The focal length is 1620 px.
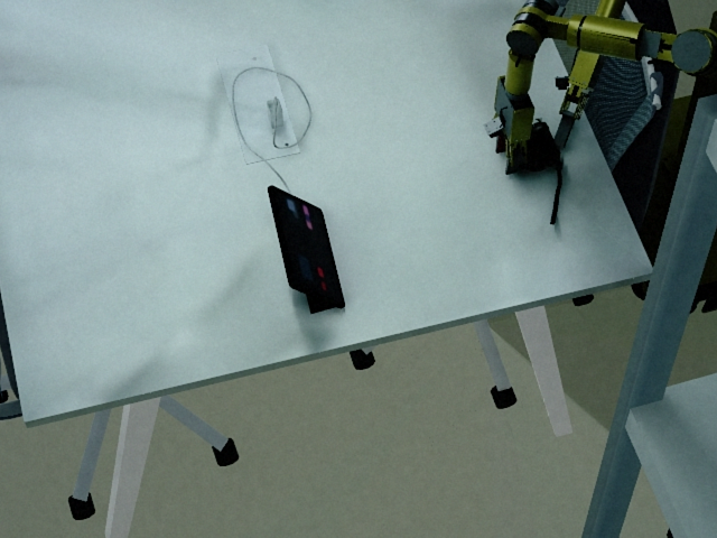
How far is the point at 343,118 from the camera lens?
10.662ft

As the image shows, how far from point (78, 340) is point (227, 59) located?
707mm

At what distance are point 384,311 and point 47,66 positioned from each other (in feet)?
2.962

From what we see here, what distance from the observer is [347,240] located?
309.0 cm

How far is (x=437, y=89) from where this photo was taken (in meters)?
3.289

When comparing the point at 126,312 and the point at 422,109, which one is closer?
the point at 126,312

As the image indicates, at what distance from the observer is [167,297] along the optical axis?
302.3 cm

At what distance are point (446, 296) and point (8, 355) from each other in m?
0.900

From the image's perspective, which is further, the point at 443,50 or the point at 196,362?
the point at 443,50

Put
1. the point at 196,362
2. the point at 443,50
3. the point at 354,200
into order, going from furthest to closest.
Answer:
1. the point at 443,50
2. the point at 354,200
3. the point at 196,362

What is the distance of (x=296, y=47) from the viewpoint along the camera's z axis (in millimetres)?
3350

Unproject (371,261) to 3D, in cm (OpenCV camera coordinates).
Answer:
(2.4, -1.4, 306.4)

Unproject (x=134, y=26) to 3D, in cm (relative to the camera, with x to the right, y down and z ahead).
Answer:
(-46.6, -50.6, 338.4)

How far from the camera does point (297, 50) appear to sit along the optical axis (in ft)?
10.975

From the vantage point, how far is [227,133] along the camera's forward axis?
10.597 ft

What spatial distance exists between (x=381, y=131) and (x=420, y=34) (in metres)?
0.268

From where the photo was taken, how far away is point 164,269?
10.030ft
